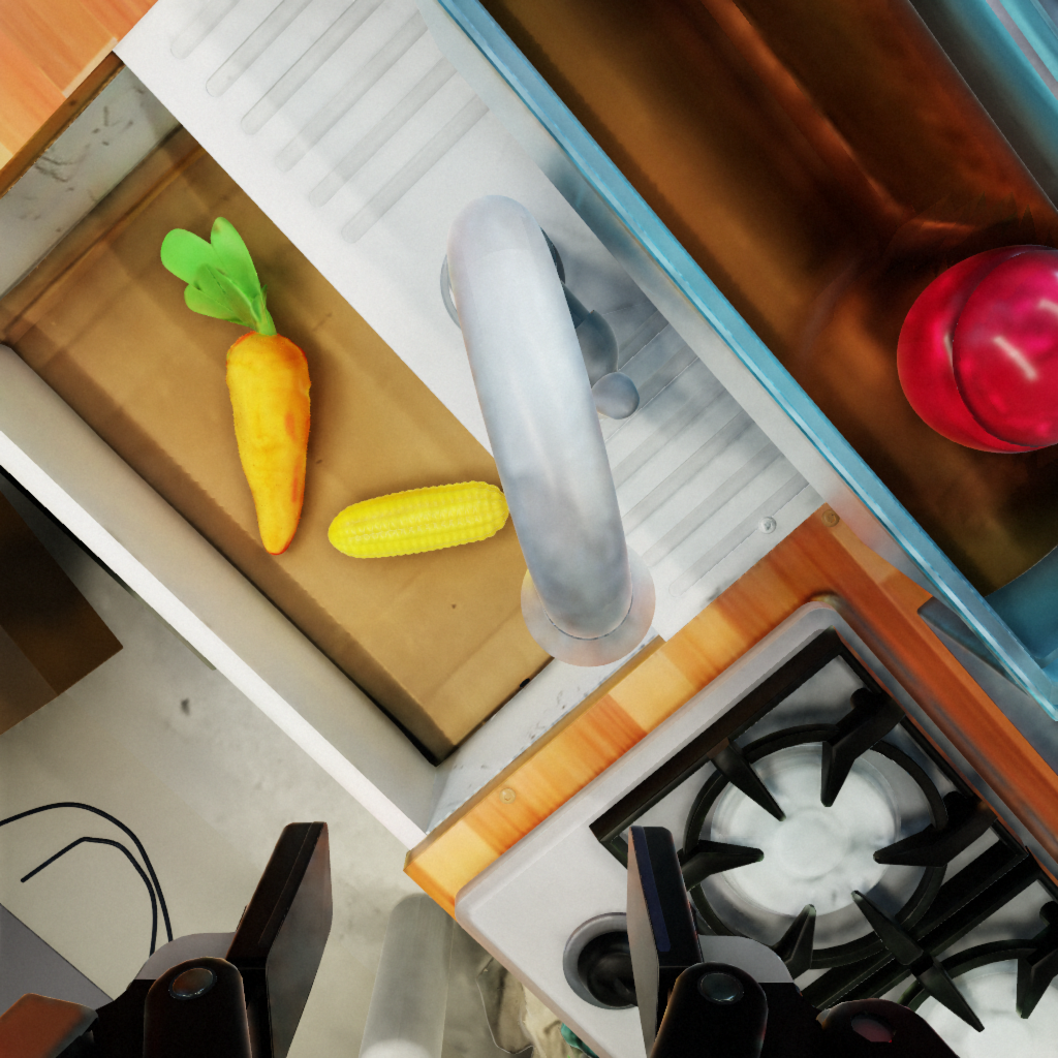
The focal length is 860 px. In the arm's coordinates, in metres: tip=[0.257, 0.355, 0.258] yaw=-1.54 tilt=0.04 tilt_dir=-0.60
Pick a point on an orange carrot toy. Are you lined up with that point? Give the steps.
Orange carrot toy: pixel (265, 438)
Where the gripper would land: (498, 529)
Error right in the picture ≈ -0.111 m
Error up in the picture ≈ 0.052 m
Picture right, in the arm's axes = (cos(yaw), sin(yaw)) = (cos(-1.54), sin(-1.54)) = (0.031, -1.000)
Picture up, in the arm's axes = (-sin(yaw), cos(yaw)) = (1.000, 0.031)
Move = error right × picture right + error up × picture up = -0.111 × (0.031, -1.000) + 0.052 × (1.000, 0.031) = (0.049, 0.113) m
Goal = tip + move = (0.257, 0.355) + (0.049, 0.113) = (0.306, 0.468) m
Length of the move = √(0.049² + 0.113²) = 0.123 m
Lined up (within 0.02 m)? 0.123 ≥ 0.02, so no
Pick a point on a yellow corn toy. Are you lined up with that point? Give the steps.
Yellow corn toy: pixel (387, 525)
Where the gripper would land: (498, 529)
Error right in the picture ≈ -0.055 m
Error up in the picture ≈ 0.009 m
Picture right, in the arm's axes = (cos(yaw), sin(yaw)) = (cos(-1.54), sin(-1.54)) = (0.031, -1.000)
Picture up, in the arm's axes = (-sin(yaw), cos(yaw)) = (1.000, 0.031)
Move = error right × picture right + error up × picture up = -0.055 × (0.031, -1.000) + 0.009 × (1.000, 0.031) = (0.007, 0.055) m
Goal = tip + move = (0.257, 0.355) + (0.007, 0.055) = (0.264, 0.410) m
Length of the move = √(0.007² + 0.055²) = 0.055 m
Lined up (within 0.02 m)? 0.055 ≥ 0.02, so no
